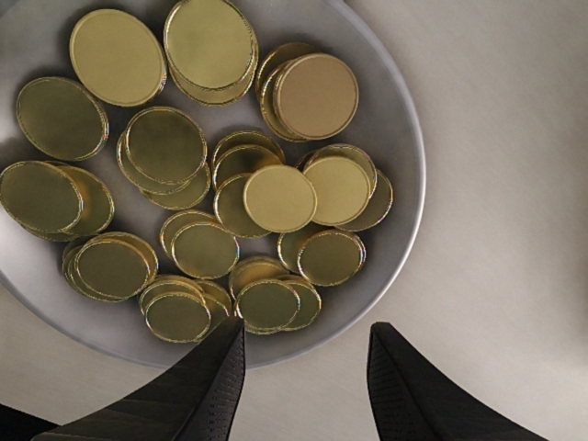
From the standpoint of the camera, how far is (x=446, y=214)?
0.193 m

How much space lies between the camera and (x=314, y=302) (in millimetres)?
198

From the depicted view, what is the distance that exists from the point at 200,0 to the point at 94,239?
11.2 centimetres

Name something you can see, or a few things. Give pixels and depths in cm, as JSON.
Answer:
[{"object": "gold coin", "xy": [277, 198], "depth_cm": 16.6}, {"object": "dull brownish-gold coin", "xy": [308, 108], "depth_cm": 15.2}]

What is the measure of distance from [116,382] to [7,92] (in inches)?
6.92

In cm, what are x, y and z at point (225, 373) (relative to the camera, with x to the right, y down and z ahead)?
(-1.8, 4.0, 9.7)

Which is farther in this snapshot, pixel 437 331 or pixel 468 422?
pixel 437 331

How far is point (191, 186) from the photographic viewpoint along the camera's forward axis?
0.170m

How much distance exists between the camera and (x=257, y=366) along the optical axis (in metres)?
0.208

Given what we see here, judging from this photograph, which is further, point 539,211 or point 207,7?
point 539,211

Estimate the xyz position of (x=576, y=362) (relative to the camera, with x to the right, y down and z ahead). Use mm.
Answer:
(198, 100, 259)

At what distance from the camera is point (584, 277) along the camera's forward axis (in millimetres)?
222

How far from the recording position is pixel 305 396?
25.3 cm

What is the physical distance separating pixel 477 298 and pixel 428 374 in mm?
158

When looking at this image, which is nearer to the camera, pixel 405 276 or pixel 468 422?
pixel 468 422

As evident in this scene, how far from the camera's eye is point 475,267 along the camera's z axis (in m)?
0.212

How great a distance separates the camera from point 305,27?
0.465 feet

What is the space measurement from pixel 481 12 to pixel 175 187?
0.148m
